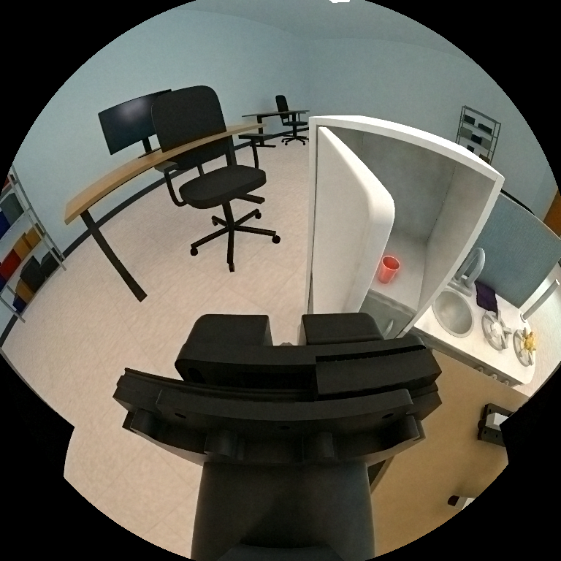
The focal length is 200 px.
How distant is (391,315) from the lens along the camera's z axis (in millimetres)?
409

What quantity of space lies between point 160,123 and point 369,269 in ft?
4.550

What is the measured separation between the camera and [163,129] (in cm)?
82.7

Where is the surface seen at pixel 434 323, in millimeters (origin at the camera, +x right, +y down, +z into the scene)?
(384, 107, 394)

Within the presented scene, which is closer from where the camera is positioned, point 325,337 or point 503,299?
point 325,337

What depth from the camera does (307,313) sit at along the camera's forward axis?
2.073ft

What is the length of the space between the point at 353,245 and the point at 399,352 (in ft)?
0.233

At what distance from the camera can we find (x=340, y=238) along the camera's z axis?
13.6 cm

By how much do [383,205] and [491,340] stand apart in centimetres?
62.0

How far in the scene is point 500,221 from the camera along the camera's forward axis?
302 mm

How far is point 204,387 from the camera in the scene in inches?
1.53

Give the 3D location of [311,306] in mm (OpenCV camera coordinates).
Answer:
(91, 76, 583)

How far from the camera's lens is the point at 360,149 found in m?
0.444

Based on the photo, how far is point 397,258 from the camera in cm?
46.9

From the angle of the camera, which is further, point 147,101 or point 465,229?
point 147,101

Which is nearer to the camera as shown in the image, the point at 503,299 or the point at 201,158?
the point at 503,299
